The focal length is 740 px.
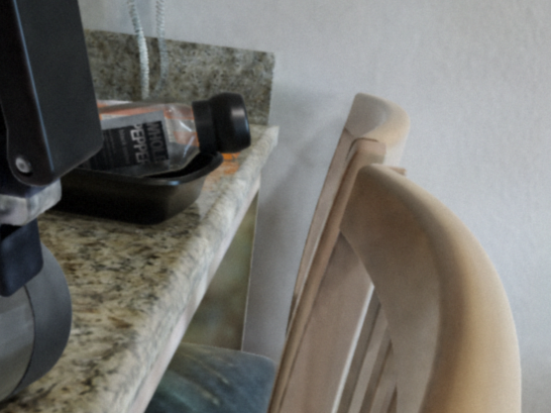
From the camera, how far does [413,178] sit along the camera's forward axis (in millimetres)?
1133

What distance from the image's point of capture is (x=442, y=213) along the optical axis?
400 mm

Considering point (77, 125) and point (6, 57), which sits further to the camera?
point (77, 125)

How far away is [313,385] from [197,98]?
62.8cm

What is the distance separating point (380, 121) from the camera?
2.865 ft

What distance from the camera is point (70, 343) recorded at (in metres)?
0.368

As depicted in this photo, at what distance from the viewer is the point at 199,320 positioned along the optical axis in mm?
1200

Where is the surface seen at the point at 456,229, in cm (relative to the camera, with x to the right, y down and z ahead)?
(9.1, 1.2, 37.0)

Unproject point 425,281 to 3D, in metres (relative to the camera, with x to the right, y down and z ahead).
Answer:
(0.070, 0.035, 0.340)

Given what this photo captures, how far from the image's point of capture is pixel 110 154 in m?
0.602

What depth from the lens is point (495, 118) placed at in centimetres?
110.0

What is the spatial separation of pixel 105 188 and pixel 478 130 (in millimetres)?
712

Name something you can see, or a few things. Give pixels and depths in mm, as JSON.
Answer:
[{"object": "wooden chair", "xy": [454, 396], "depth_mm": 203}, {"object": "wall phone", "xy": [137, 27], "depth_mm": 1075}]

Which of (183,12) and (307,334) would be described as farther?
(183,12)

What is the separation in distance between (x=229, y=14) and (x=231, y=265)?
383mm

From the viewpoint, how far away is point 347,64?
1.100 meters

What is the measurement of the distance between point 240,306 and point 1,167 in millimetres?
988

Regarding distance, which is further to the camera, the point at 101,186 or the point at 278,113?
the point at 278,113
